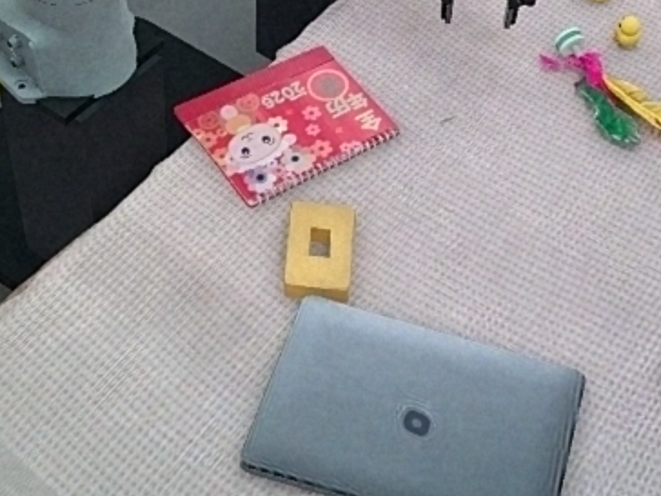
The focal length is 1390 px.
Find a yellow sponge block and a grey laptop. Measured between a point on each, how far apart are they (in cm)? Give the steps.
Yellow sponge block: pixel (331, 269), depth ≈ 150.8 cm
Grey laptop: pixel (456, 440), depth ≈ 140.2 cm
Difference across the image ≈ 21.2 cm
Depth difference = 150.8 - 140.2 = 10.6 cm
Distance = sqrt(difference across the image^2 + depth difference^2) = sqrt(21.2^2 + 10.6^2) = 23.7 cm
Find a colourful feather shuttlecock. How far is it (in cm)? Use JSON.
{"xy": [600, 88], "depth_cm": 176.8}
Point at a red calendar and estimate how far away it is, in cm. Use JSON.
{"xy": [309, 137], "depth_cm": 165.5}
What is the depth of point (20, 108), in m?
1.70
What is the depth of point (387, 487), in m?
1.36
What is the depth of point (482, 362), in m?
1.47
